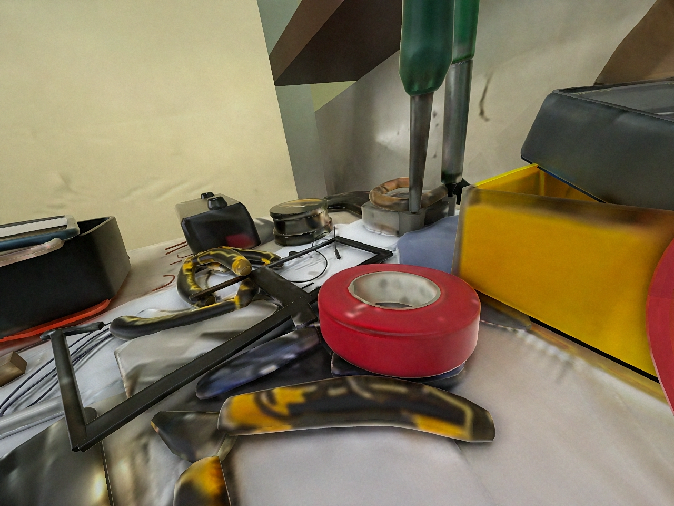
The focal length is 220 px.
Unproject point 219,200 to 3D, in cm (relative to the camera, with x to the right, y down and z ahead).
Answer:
(-11.9, -5.3, 21.9)

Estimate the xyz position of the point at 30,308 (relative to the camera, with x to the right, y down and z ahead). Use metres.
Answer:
(-0.210, 0.038, 0.147)

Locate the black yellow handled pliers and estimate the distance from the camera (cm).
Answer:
(235, 263), 16.2 cm

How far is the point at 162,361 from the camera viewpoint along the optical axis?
105 millimetres

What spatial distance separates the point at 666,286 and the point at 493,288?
50 mm

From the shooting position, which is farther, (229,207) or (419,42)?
(229,207)

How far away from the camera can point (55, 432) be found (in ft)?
0.284

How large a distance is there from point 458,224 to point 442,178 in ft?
0.430

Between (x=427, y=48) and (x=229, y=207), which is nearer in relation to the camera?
(x=427, y=48)

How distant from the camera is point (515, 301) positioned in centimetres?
9.4

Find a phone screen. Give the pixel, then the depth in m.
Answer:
(59,222), 0.191 m

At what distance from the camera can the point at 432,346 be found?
7.2 cm

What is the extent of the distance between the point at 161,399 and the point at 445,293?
12.3 cm

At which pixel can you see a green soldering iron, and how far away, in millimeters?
(418, 59), 115 millimeters

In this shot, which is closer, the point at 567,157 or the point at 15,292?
the point at 567,157

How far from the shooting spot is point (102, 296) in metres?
0.170

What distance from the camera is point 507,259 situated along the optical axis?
9.2 centimetres

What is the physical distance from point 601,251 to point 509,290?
0.033 metres

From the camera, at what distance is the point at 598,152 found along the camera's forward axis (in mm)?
94

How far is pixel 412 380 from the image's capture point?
0.274 feet

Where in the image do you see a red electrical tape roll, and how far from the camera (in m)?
(350, 298), 0.098 m
